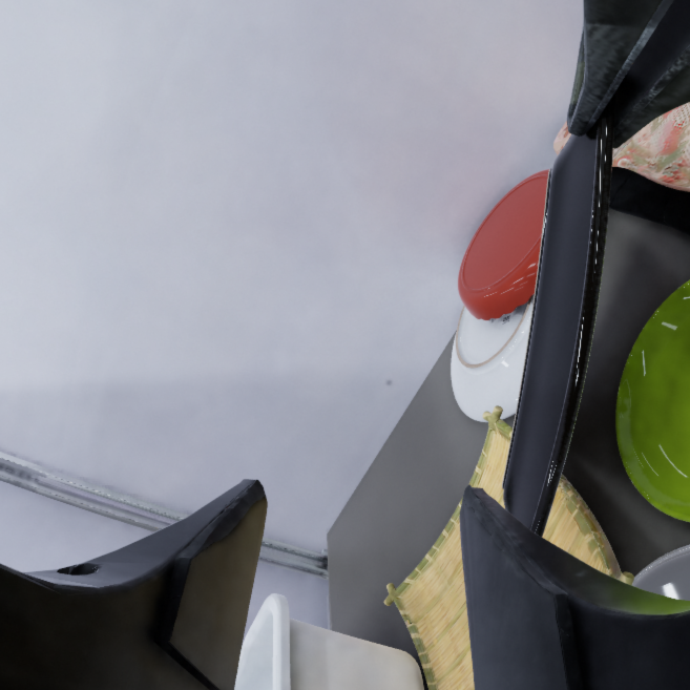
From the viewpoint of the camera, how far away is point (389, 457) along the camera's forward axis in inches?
25.72

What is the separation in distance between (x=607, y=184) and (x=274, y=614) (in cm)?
35.5

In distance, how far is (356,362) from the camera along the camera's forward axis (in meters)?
0.632

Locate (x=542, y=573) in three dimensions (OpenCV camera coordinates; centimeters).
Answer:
(3.5, 3.9, 7.9)

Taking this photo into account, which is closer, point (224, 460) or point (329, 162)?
point (329, 162)

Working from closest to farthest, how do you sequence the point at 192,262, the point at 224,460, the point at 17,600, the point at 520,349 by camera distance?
the point at 17,600 < the point at 520,349 < the point at 192,262 < the point at 224,460

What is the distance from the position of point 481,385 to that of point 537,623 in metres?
0.401

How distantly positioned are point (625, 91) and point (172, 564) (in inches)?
6.93

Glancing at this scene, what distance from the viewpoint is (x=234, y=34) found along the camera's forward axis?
452mm

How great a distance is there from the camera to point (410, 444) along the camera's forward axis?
0.608m

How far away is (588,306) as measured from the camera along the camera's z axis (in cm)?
15.2

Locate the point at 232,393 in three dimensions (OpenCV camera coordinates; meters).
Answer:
(-0.142, 0.058, 0.644)

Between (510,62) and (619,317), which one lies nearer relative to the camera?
(619,317)

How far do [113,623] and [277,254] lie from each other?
0.527m

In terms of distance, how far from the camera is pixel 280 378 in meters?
0.637

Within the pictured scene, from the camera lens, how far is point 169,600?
7.5 centimetres

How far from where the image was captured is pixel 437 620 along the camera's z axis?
1.287 ft
